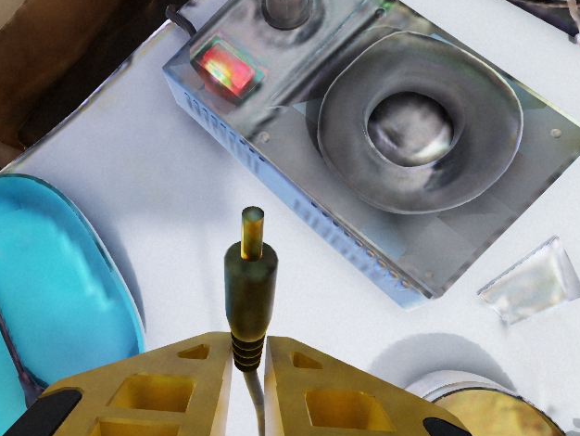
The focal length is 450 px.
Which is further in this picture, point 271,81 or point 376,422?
point 271,81

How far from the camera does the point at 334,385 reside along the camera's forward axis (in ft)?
0.244

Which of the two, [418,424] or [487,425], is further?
[487,425]

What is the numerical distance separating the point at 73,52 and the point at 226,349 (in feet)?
2.342

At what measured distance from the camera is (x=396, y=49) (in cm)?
17.3

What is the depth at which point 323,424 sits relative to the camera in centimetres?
7.7

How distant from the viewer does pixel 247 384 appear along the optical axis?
0.321 feet

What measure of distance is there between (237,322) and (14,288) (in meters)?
0.199

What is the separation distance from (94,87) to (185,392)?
0.664 metres

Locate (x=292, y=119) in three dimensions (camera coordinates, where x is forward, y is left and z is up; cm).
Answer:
(18.8, 0.0, 4.2)

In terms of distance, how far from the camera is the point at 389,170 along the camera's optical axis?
16.7 cm

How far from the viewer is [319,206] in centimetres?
18.6

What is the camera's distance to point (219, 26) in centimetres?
19.6

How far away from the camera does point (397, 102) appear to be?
0.181m

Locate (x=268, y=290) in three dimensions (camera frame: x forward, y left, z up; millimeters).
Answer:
(73, 4, -11)

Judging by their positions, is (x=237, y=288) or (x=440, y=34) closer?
(x=237, y=288)

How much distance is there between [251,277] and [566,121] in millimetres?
163

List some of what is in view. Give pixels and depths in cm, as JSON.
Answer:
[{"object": "blue solder pot", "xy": [357, 86], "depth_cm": 17.2}, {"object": "barrel plug cable", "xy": [258, 295], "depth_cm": 7.2}, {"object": "small silvery rectangle", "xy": [555, 270], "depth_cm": 21.5}]
